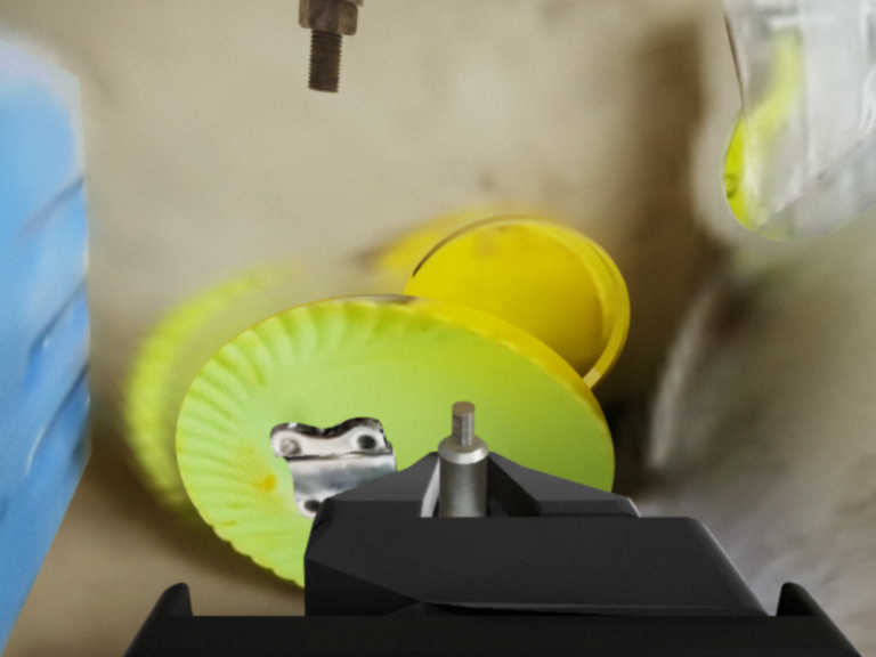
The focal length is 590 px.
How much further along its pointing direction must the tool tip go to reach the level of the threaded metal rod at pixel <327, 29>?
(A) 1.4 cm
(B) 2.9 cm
(A) 1.4 cm
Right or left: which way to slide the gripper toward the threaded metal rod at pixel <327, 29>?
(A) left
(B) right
(A) left
